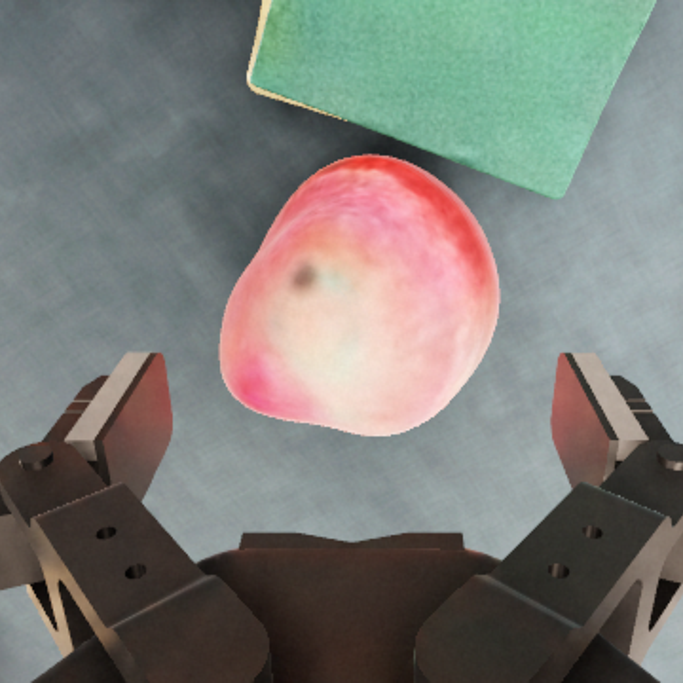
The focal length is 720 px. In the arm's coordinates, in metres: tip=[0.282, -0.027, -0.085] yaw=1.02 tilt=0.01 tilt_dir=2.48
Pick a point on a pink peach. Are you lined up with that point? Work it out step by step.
Pink peach: pixel (378, 277)
Spot straight below the gripper: (362, 358)
Gap right in the picture ≈ 0.003 m
Gap up in the picture ≈ 0.017 m
Picture right, in the arm's axes = (cos(yaw), sin(yaw)) = (cos(1.02), sin(1.02)) = (0.523, 0.852)
Picture up, in the arm's axes = (-sin(yaw), cos(yaw)) = (-0.852, 0.523)
Move = gap right × picture right + gap up × picture up = 0.003 × (0.523, 0.852) + 0.017 × (-0.852, 0.523) = (-0.013, 0.011) m
New position = tip + move = (0.282, -0.027) + (-0.013, 0.011) = (0.269, -0.016) m
Length of the move = √((-0.013)² + 0.011²) = 0.017 m
Lined up (within 0.02 m)? 0.017 < 0.02, so yes
